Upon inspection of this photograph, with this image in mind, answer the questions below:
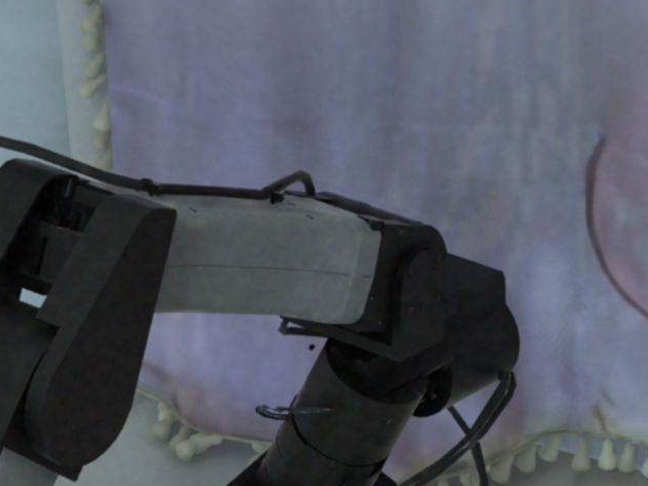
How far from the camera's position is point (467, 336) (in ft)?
6.59

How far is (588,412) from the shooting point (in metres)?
2.25

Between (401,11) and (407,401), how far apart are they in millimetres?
271

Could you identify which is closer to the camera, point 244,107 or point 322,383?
point 322,383

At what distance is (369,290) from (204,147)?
0.33 meters

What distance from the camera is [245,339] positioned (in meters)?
2.27

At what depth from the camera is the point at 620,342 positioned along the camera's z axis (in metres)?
2.21

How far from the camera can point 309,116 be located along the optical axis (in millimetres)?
2185

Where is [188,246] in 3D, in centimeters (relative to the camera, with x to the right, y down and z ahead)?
(-6.3, 0.1, 179.6)

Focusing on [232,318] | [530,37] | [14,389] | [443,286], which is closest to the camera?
[14,389]

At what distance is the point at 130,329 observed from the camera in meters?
1.75

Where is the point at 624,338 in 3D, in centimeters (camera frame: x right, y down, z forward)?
(17.2, 5.5, 220.5)

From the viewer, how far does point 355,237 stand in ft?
6.21

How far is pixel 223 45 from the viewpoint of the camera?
2.21 meters

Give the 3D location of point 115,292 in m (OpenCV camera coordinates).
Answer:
(-0.094, 0.022, 1.736)

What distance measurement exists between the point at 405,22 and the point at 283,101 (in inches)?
4.01

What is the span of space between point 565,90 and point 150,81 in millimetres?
275

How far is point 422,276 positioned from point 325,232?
0.245 ft

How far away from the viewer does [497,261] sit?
2171mm

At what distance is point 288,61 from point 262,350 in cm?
19.1

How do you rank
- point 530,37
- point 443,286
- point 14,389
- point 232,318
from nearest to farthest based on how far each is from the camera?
point 14,389
point 443,286
point 530,37
point 232,318

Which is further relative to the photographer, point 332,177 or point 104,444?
point 332,177
